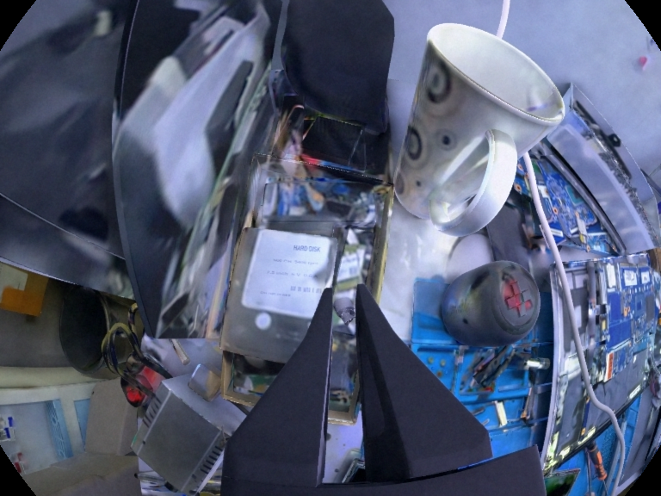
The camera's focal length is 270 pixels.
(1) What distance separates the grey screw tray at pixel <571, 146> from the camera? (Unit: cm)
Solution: 19.3 cm
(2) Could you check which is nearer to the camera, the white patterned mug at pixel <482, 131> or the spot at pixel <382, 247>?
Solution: The white patterned mug at pixel <482, 131>
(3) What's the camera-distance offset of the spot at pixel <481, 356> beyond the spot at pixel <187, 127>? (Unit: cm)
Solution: 7.8 cm
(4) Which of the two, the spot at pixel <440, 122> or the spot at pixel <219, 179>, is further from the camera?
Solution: The spot at pixel <219, 179>
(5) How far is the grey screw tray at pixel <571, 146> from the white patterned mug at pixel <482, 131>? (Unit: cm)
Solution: 21.7 cm
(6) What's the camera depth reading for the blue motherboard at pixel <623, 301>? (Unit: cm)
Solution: 16.1 cm
